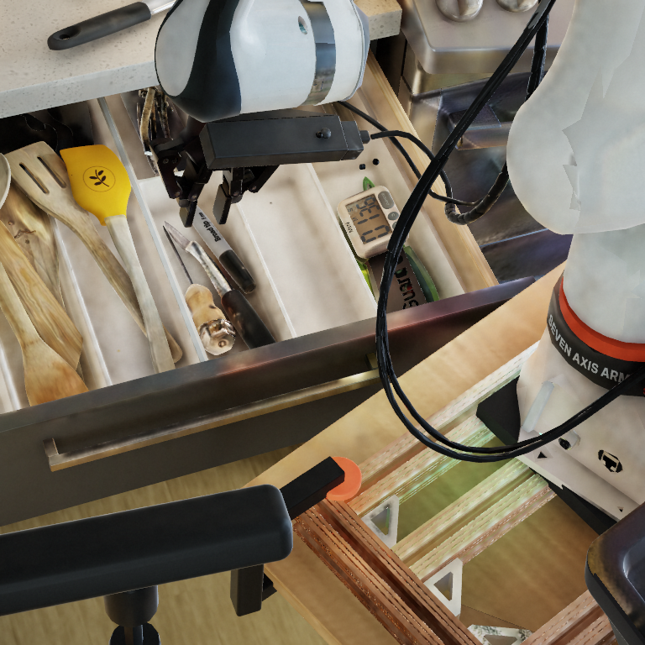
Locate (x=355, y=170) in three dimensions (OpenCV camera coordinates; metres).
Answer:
(0.037, -0.170, 1.732)

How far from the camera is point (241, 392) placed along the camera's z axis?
4.771 ft

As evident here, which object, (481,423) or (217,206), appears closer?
(481,423)

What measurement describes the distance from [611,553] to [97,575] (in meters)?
0.42

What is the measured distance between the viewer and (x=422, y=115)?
5.762ft

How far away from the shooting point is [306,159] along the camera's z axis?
139.3 cm

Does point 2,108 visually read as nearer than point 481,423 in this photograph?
No

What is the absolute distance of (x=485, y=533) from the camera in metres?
1.26

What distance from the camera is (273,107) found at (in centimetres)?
128.0

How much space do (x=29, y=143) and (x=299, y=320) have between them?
37.7 cm

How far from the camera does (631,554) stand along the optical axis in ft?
3.54

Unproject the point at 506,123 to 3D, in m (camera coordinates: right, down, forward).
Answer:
(0.210, -0.228, 1.765)

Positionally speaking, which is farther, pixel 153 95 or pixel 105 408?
pixel 153 95

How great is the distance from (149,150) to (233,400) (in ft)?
1.10

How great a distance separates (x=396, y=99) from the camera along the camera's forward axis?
5.530ft

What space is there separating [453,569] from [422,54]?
0.64 metres

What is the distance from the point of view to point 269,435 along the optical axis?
1533 mm
